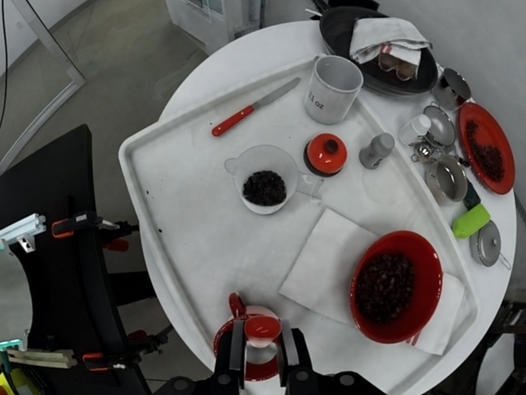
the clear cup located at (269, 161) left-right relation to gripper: right
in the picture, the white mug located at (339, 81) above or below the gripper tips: above
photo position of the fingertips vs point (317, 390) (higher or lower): higher
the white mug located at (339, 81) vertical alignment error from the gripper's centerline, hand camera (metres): up by 0.214
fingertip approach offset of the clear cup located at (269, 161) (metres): 0.232
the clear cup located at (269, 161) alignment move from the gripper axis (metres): right by 0.020 / up by 0.072
